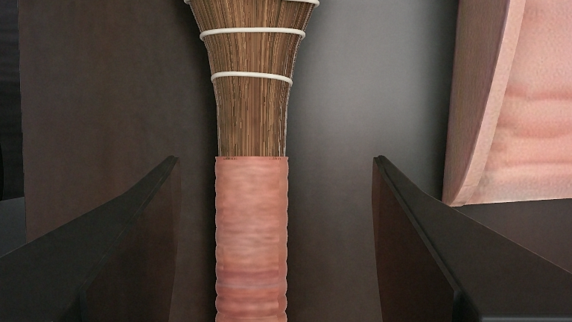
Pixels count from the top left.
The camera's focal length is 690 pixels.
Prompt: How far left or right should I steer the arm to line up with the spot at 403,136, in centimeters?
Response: Something like 5.0 cm right.

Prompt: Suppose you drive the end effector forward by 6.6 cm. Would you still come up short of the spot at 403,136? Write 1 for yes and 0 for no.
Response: 1

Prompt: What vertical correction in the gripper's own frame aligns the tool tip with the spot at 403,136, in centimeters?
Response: Move the gripper 1.8 cm down.

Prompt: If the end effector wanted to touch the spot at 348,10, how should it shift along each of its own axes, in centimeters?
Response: Move 2.8 cm right, 3.1 cm up and 12.1 cm forward.

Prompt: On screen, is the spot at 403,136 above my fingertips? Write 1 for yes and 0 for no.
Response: 1.

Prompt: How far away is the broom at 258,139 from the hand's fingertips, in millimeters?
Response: The broom at 258,139 is 80 mm away.

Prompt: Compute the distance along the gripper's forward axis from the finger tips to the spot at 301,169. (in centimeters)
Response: It's 10.1 cm.

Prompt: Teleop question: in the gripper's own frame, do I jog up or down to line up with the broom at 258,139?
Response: You'd move down.

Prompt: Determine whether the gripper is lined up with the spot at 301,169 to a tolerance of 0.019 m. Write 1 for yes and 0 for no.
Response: 0

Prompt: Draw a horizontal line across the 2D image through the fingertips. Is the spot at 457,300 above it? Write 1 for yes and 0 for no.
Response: 0.

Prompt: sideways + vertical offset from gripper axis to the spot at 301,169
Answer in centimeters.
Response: Shift 0.8 cm right and 2.9 cm down.

